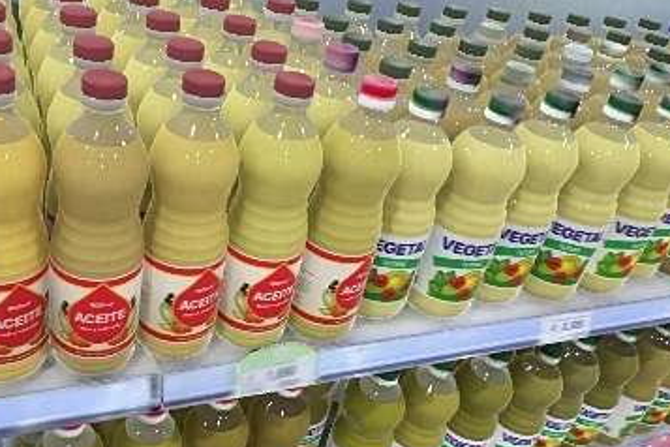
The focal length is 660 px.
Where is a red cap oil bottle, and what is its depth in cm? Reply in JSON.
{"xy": [111, 171], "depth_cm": 49.0}
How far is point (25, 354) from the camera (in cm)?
56.4
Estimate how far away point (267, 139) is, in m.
0.547
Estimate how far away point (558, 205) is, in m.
0.753
